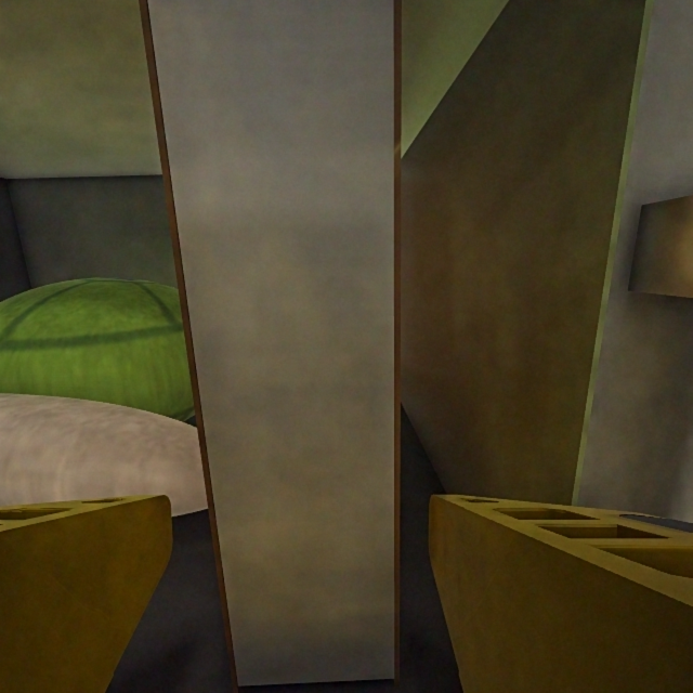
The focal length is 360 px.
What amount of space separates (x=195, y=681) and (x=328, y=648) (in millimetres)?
38

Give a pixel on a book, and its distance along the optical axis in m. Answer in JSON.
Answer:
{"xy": [289, 82], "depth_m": 0.060}

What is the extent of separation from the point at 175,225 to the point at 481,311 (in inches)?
3.62

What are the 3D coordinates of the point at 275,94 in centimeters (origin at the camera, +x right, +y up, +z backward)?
(-1.2, 4.3, -6.0)

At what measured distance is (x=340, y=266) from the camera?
0.220ft

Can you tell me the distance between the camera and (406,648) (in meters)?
0.099

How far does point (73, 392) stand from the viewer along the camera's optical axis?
0.538 feet

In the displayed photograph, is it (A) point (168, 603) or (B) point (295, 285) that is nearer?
(B) point (295, 285)

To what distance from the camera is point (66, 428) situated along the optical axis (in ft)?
0.430

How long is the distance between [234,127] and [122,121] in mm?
191

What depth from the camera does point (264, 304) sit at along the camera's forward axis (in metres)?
0.068

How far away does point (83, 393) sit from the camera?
16.5 cm

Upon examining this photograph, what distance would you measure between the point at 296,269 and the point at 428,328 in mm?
127

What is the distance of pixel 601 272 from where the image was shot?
6.4cm

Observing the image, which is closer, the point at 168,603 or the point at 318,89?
the point at 318,89

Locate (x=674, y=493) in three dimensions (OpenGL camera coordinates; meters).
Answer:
(0.070, -0.031, -0.077)

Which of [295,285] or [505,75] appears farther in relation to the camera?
[505,75]

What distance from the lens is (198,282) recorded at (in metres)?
0.067
